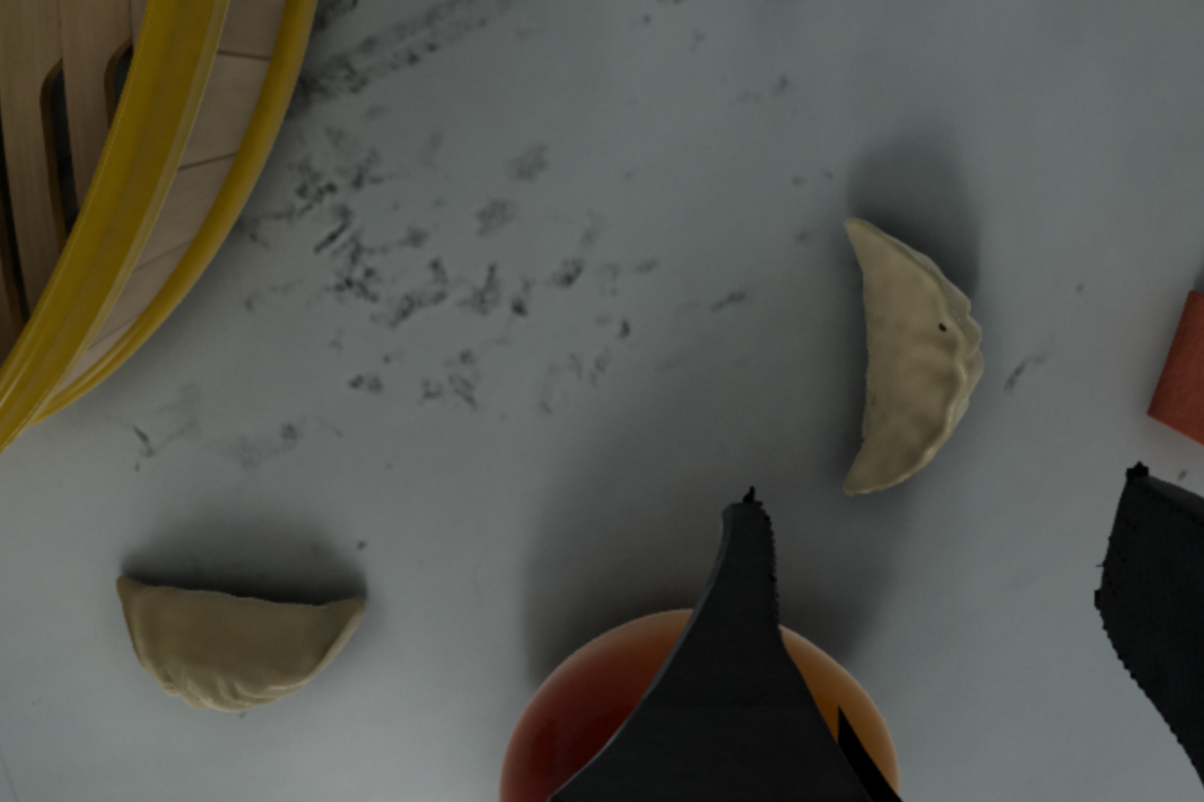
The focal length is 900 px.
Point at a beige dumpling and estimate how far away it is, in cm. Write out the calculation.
Pixel: (944, 350)
Endpoints: (913, 249), (913, 473)
Size in the image = 473 - 249 = 224 px
Real size ≈ 4.4 cm
Distance from the camera = focal length * real size / size in the image = 900 * 4.4 / 224 = 17.7 cm
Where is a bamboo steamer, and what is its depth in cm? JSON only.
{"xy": [200, 40], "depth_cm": 10.1}
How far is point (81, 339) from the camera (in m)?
0.106
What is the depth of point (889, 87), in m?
0.178
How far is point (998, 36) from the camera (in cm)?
18.0
